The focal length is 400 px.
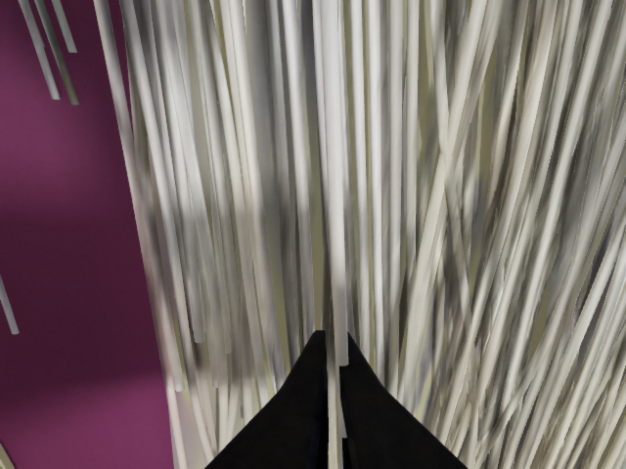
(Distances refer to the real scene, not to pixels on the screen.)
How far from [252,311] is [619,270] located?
0.354ft

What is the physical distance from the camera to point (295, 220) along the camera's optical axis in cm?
12.4

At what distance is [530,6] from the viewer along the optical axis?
0.303 feet

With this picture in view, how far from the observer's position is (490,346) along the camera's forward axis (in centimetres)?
12.7

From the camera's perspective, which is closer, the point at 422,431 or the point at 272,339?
the point at 422,431

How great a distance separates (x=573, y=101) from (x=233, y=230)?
9.5 cm

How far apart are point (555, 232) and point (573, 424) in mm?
77

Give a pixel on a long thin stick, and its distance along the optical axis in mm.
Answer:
[338,314], 81 mm

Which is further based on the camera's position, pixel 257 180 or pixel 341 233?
pixel 257 180

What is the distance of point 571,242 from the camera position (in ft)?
0.38

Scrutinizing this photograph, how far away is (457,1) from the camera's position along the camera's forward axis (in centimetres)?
9.0

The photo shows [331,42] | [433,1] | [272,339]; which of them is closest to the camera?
[331,42]

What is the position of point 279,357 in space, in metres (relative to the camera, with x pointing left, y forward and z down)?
(0.011, 0.137, 0.042)

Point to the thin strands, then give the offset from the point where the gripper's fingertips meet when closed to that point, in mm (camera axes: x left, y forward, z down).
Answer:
(374, 184), offset (-11, -6, -45)

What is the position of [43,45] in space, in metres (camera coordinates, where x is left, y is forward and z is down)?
(0.064, 0.096, -0.045)

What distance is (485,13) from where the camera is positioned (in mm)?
89

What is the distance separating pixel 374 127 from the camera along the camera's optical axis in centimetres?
10.1

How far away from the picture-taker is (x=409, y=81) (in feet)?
0.32

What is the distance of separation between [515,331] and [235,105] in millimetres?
110
